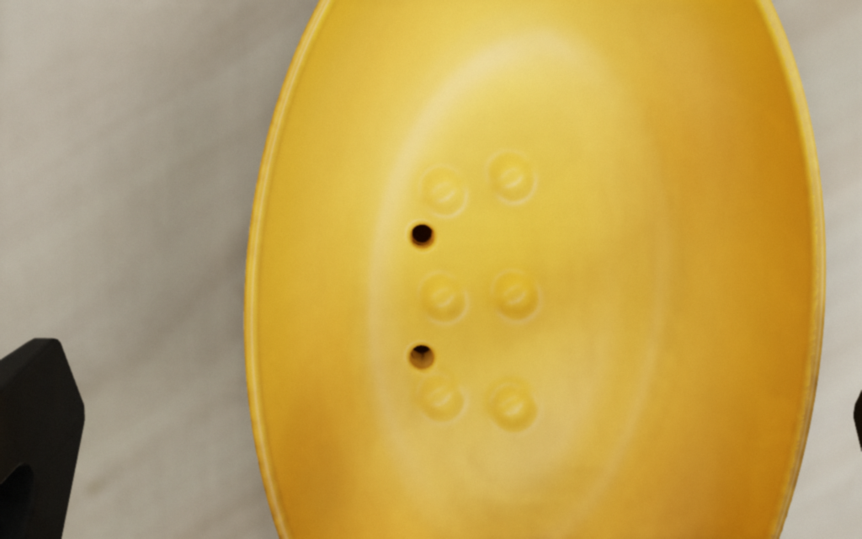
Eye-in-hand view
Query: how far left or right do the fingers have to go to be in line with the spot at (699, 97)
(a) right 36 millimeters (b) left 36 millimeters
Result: a
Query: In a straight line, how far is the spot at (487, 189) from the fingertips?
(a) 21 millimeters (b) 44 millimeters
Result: b
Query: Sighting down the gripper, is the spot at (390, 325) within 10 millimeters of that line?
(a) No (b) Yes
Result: a
